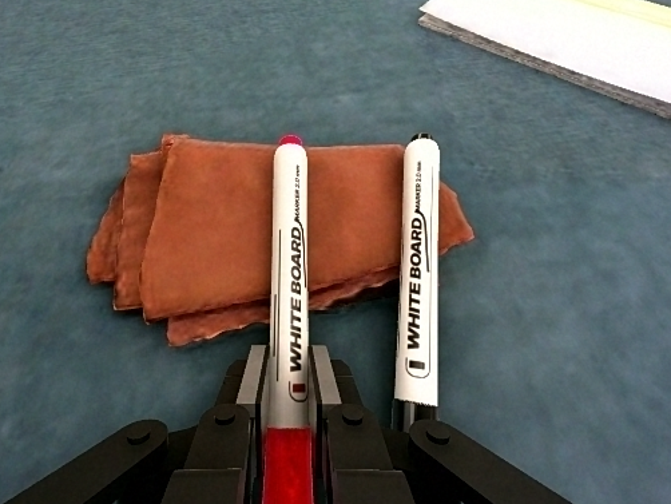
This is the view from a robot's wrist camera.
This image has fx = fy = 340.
Distance from the fingertips to the black marker at pixel x=409, y=337: 4.6 centimetres.
